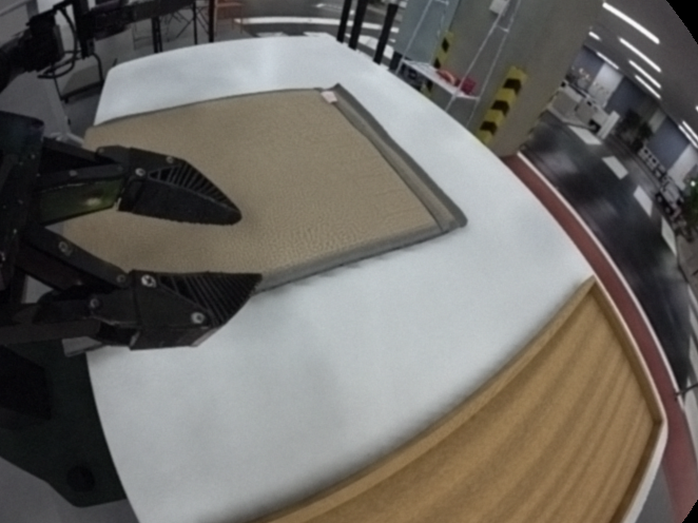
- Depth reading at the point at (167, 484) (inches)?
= 5.1
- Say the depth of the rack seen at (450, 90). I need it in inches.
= 64.0
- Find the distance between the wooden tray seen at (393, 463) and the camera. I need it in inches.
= 6.0
